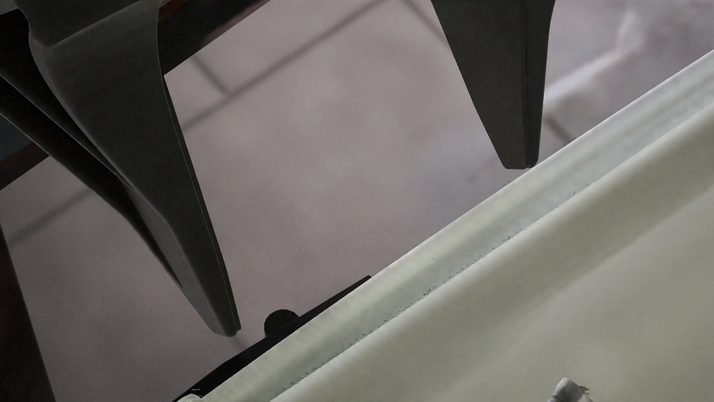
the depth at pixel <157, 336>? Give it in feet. About 5.5 ft.
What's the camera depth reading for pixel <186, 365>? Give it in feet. About 5.5 ft.
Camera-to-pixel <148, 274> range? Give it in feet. About 5.6 ft.
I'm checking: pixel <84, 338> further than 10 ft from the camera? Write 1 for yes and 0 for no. 0
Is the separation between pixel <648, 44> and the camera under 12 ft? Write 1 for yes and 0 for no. 1
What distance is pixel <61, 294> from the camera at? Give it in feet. About 5.6 ft.
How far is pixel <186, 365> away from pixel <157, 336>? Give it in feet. About 0.1 ft.
